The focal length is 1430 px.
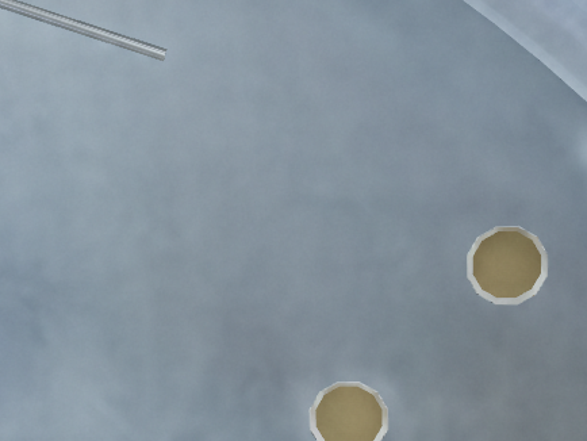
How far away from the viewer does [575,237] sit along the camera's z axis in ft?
0.346

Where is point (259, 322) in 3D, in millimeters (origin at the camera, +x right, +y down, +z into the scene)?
(-3, 8, 109)

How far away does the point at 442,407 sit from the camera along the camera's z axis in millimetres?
109

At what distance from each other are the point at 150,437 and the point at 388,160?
2.8cm

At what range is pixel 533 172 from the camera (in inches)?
4.13

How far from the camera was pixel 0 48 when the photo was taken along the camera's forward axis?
0.348ft

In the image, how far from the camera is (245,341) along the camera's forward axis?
4.29 inches

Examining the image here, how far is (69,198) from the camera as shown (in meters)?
0.108

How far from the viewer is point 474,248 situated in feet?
0.349

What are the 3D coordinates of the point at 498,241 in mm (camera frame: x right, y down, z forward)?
(15, 2, 107)

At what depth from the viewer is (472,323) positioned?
10.7 centimetres

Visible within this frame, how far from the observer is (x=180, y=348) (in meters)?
0.109

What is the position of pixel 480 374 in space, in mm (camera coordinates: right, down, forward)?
(14, 12, 108)
